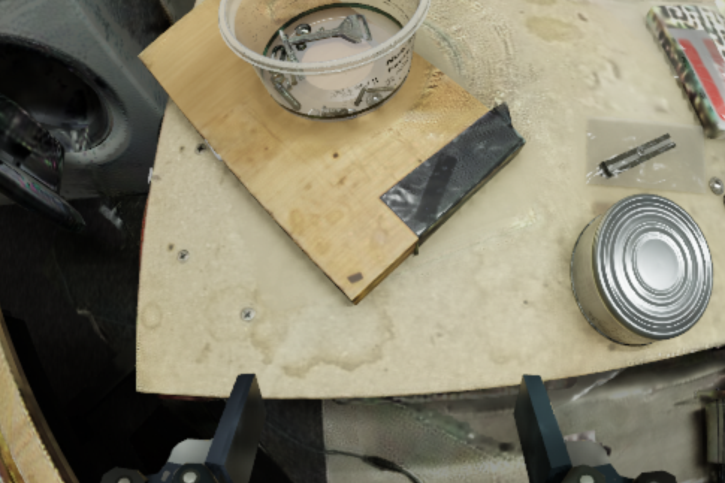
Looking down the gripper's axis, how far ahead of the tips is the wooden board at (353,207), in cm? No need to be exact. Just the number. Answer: 11
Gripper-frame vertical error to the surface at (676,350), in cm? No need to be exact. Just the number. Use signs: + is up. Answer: -6
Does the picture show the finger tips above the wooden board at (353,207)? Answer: no
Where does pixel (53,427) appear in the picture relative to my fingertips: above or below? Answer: below
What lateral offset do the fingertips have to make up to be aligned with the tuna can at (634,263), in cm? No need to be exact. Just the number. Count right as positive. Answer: +13
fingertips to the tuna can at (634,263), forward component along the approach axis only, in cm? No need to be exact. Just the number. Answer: 7
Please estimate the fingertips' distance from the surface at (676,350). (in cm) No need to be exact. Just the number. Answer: 19
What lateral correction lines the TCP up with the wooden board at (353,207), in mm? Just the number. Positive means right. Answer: -22
